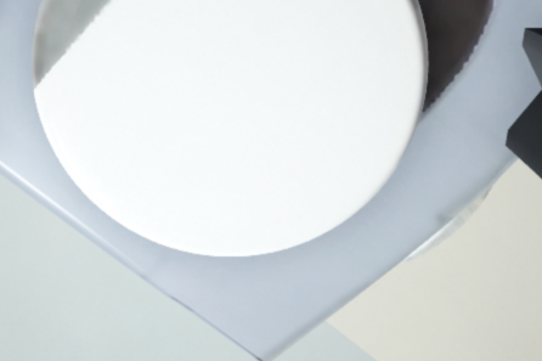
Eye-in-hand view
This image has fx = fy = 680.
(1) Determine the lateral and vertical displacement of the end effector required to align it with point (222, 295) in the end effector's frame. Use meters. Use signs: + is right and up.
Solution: (-0.003, -0.058)
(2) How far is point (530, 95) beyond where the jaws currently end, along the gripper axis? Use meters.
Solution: 0.006
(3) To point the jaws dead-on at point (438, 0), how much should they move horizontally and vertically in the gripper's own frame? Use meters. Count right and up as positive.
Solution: (+0.037, +0.011)
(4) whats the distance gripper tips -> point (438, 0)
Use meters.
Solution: 0.039
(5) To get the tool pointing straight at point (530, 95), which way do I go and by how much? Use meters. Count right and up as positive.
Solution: (+0.058, -0.007)
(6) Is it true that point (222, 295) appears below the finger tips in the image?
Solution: yes
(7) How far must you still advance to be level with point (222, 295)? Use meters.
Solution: 0.009
